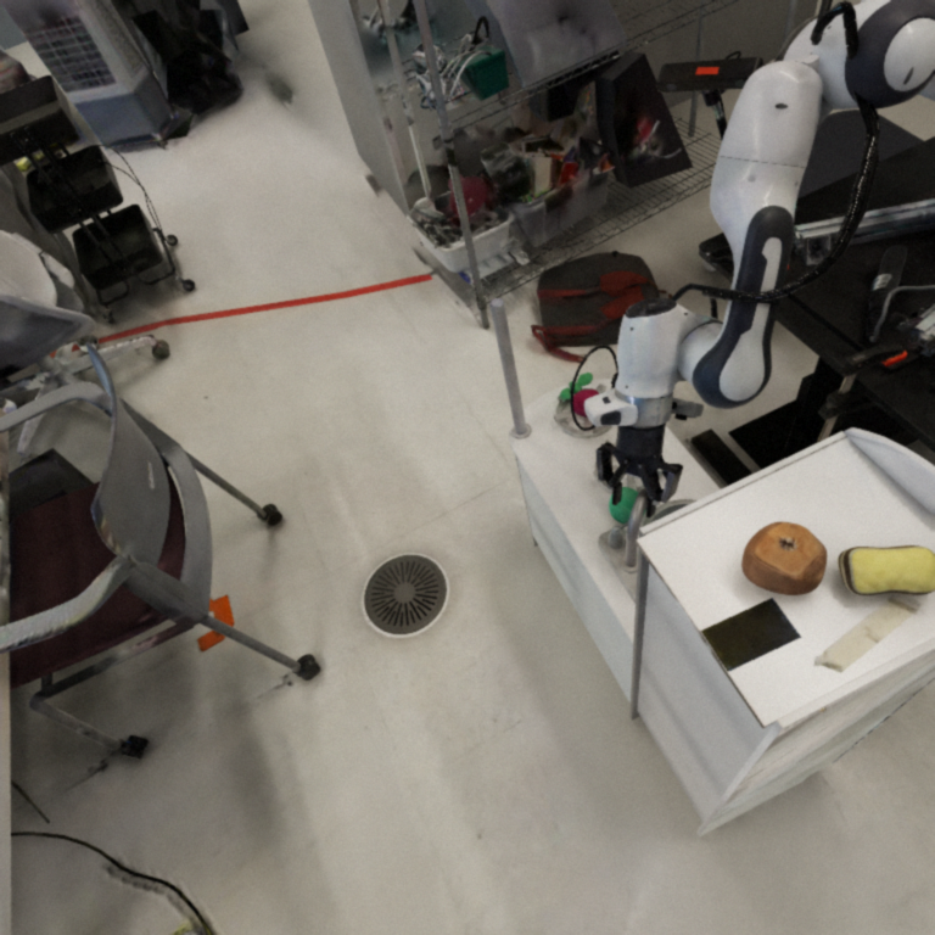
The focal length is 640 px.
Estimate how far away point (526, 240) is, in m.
2.256
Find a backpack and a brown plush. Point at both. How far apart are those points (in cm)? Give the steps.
Backpack: at (565, 290), depth ≈ 215.6 cm
Brown plush: at (785, 556), depth ≈ 66.4 cm
Difference across the image ≈ 68.6 cm
Depth difference = 215.6 - 66.4 = 149.2 cm
Total distance = sqrt(difference across the image^2 + depth difference^2) = sqrt(68.6^2 + 149.2^2) = 164.2 cm
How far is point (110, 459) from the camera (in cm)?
107.2
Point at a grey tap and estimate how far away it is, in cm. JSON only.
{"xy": [632, 561], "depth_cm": 112.4}
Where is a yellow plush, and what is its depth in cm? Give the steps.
Location: (902, 565)
Opposite edges: (886, 546), (886, 592)
Size in the image = 592 - 546 = 46 px
Physical size ≈ 4.7 cm
Depth = focal length * physical size / size in the image = 640 * 4.7 / 46 = 65.4 cm
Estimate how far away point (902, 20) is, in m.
0.694
